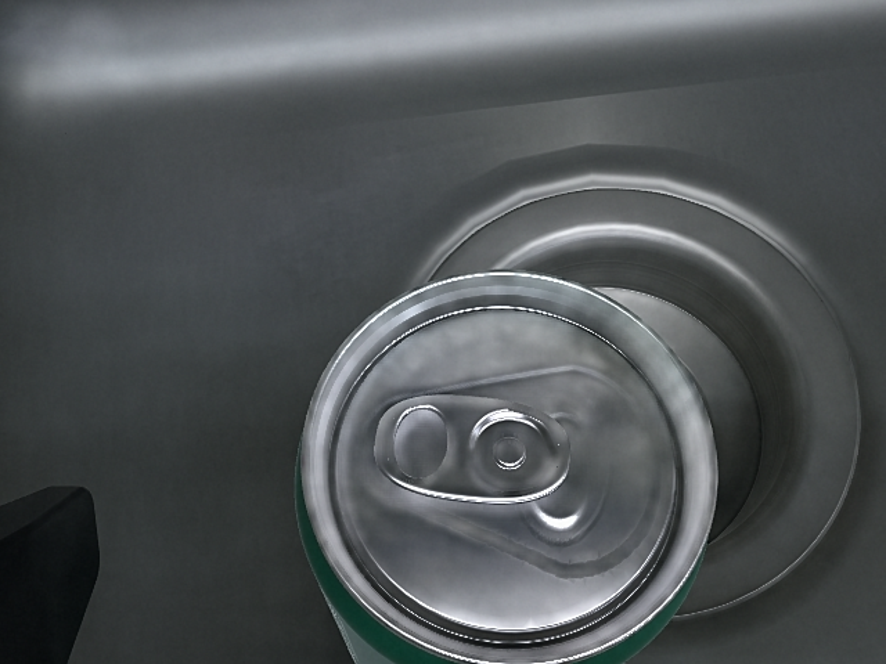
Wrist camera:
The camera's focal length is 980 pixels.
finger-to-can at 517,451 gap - 21mm.
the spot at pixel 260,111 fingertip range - 191mm.
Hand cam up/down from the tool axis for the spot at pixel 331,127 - Up.
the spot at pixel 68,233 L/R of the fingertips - Left.
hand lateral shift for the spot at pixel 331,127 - Left 36mm.
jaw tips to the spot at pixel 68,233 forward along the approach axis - 154mm.
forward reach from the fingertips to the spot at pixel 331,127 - 177mm.
